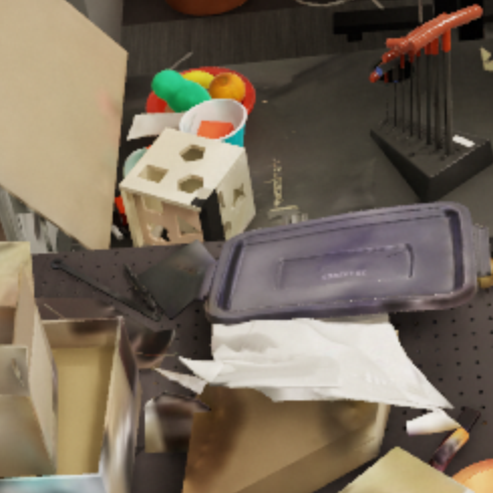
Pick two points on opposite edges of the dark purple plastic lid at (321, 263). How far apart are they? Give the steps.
Actual span ≈ 39.2 cm
Opposite edges: (205, 273), (488, 251)
Span in pixels = √((488 - 205)² + (273 - 251)²) = 284 px
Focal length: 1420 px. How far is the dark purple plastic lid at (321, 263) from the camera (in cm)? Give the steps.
Distance = focal length · actual span / span in pixels = 1420 · 39.2 / 284 = 196.0 cm
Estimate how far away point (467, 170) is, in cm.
225.1
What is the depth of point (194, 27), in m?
3.90
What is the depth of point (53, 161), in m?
2.16
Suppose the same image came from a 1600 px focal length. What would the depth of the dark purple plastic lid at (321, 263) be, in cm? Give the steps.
Distance = focal length · actual span / span in pixels = 1600 · 39.2 / 284 = 220.8 cm
